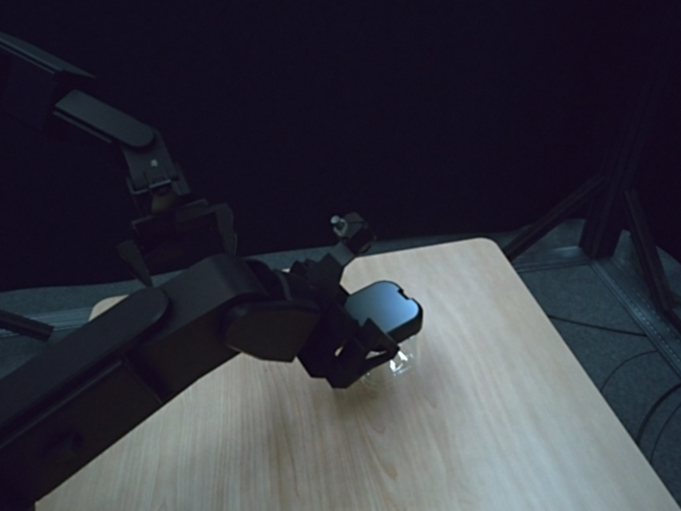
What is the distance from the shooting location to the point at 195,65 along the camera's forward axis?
1433 millimetres

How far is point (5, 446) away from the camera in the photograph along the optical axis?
0.301 metres

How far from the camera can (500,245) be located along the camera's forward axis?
67.82 inches

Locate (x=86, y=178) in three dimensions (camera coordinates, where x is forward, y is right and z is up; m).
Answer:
(1.533, -0.806, 0.244)

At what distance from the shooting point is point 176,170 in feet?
2.213

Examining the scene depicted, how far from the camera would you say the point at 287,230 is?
1.757 m

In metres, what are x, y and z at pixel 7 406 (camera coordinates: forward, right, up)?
(0.311, -0.214, -0.097)

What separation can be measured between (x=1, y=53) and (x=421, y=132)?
1.187 meters

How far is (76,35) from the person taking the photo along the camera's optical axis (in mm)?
1327

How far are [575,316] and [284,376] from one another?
1.153 m

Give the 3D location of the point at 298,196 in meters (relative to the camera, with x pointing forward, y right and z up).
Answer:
(1.700, -0.146, 0.209)

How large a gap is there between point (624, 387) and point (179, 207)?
1.185 meters

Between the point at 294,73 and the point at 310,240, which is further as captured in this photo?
the point at 310,240

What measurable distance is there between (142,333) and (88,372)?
0.135 ft

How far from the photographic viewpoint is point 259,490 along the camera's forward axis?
1.534 feet

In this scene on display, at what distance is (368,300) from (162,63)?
1.214m

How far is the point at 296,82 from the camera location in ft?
4.906

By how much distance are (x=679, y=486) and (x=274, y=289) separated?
1109mm

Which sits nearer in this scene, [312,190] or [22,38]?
[22,38]

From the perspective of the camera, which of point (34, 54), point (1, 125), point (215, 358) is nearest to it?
point (215, 358)

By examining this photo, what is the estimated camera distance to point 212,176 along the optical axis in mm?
1617

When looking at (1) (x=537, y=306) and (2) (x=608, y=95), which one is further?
(2) (x=608, y=95)

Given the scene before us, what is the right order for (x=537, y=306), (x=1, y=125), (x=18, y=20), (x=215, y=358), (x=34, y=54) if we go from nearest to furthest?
1. (x=215, y=358)
2. (x=537, y=306)
3. (x=34, y=54)
4. (x=18, y=20)
5. (x=1, y=125)
